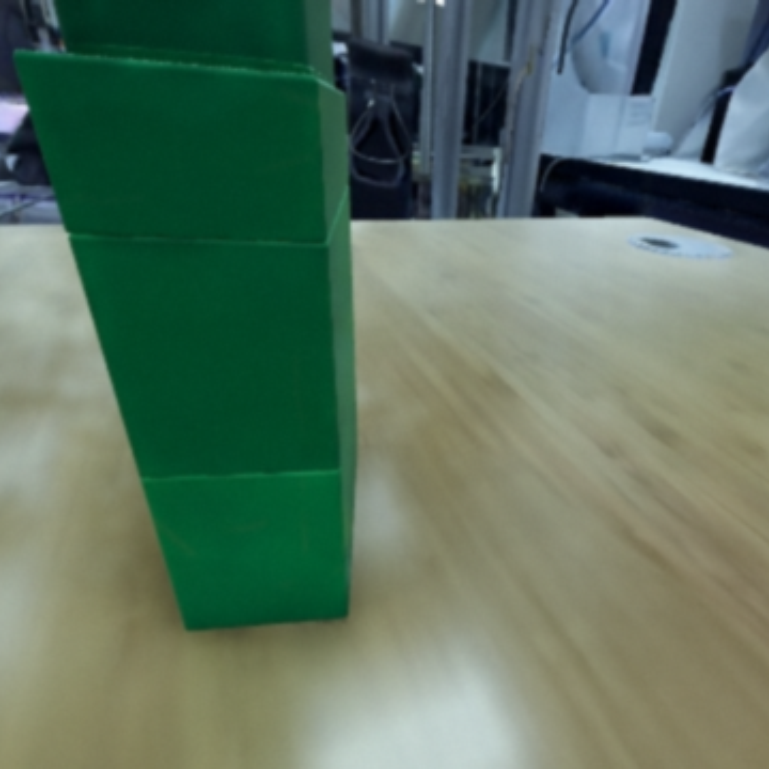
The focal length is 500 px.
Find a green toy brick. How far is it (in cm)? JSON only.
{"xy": [184, 154], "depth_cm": 5.8}
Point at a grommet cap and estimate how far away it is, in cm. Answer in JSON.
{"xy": [710, 250], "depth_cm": 44.3}
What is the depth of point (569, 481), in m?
0.146
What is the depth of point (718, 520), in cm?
13.5
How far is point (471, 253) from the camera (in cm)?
38.5
